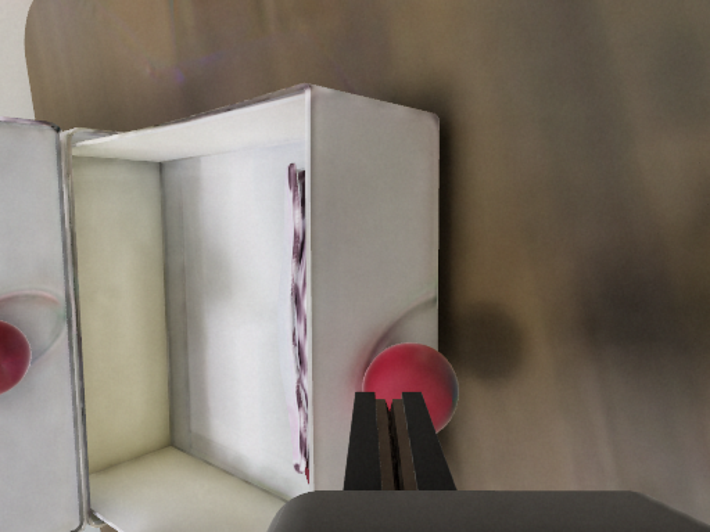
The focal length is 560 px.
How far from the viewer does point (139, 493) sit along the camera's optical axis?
28.2cm

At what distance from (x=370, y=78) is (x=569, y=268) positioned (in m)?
0.11

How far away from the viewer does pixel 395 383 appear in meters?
0.16

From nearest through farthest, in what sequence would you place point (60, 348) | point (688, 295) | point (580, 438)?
point (688, 295) → point (580, 438) → point (60, 348)

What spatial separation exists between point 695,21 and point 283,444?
234 millimetres

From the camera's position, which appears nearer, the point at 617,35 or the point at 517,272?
the point at 617,35

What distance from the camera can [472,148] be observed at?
206 mm

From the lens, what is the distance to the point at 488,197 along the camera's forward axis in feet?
0.67

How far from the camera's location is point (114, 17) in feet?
1.18

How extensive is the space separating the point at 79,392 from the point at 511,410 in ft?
0.62

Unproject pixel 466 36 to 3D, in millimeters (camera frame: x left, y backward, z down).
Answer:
(-40, -204, -83)

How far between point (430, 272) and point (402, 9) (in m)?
0.10

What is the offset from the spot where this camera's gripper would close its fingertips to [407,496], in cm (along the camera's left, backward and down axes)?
(0.4, 8.6, -2.6)

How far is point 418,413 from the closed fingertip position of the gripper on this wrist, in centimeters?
1.6

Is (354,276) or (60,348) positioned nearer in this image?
(354,276)

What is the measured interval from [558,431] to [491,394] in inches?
1.03

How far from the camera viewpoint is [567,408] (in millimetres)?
191

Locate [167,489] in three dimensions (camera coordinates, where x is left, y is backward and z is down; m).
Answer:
(0.096, -0.287, 0.114)

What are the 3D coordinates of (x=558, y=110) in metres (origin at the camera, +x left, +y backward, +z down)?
(-0.067, -0.185, -0.051)

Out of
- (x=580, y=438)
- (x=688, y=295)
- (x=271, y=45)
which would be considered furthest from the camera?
(x=271, y=45)

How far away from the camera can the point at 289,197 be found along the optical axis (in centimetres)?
23.7

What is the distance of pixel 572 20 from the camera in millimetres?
180

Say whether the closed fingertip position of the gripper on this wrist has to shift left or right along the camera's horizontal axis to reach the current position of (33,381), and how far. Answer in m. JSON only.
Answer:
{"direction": "left", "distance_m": 0.144}

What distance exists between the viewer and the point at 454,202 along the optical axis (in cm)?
21.3

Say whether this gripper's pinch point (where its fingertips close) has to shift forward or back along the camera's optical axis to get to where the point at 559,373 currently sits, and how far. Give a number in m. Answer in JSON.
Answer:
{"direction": "forward", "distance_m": 0.074}

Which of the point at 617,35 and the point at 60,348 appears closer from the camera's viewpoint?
the point at 617,35

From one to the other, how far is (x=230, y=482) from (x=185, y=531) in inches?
1.85
